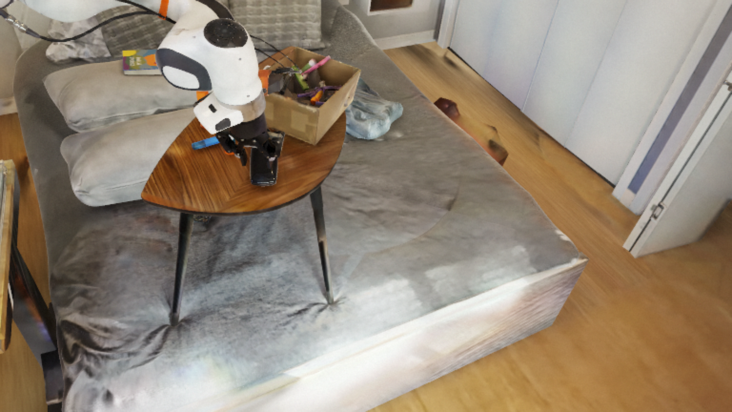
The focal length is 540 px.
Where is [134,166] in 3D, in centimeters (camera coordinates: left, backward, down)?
(71.7, -167.3, -12.3)

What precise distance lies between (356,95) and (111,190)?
39.89 inches

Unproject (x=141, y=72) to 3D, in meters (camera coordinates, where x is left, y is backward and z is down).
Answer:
(0.770, -1.850, -0.459)

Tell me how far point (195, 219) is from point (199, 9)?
0.938 m

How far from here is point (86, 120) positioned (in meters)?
1.726

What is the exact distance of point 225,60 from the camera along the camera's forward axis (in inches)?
35.26

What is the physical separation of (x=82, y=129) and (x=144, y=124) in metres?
0.200

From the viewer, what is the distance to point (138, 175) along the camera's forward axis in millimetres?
1684

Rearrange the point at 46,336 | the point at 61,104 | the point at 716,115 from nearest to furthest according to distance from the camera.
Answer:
the point at 46,336, the point at 61,104, the point at 716,115

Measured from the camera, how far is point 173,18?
3.318ft

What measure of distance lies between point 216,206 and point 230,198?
0.117ft

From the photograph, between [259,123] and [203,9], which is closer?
[203,9]

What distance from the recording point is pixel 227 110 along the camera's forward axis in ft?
3.241

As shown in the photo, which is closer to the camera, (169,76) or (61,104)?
(169,76)

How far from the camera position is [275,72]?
3.609 feet

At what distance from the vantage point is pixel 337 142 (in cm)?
137.1

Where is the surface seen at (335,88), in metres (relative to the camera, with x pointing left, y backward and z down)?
(0.084, -1.461, -0.319)

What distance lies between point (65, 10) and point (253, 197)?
494 mm

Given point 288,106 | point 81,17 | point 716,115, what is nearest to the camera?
point 81,17

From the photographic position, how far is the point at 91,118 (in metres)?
1.727

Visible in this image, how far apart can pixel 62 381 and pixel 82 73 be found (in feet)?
3.243

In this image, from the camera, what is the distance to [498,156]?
2.466 metres

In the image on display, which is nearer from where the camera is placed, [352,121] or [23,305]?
[23,305]
